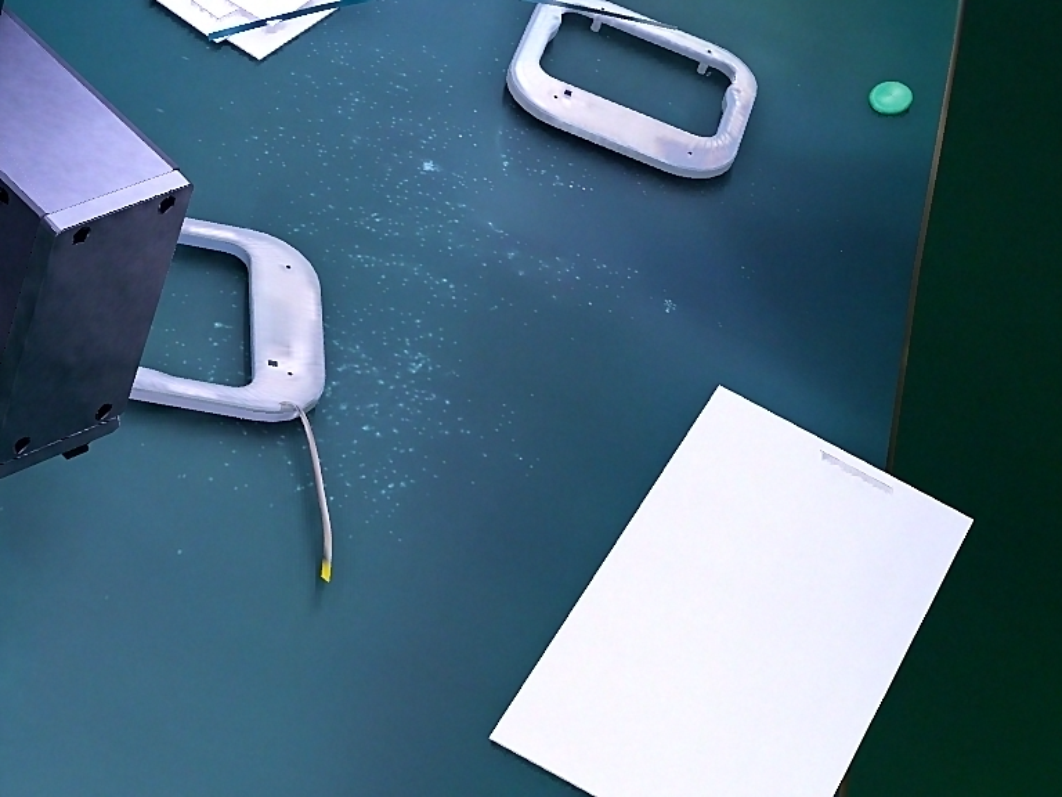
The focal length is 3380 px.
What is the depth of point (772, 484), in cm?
116.3
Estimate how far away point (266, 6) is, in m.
1.273
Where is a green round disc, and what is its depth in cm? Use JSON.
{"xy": [885, 97], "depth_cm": 136.7}
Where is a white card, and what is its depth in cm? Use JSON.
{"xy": [729, 639], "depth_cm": 109.7}
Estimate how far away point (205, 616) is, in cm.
103.5
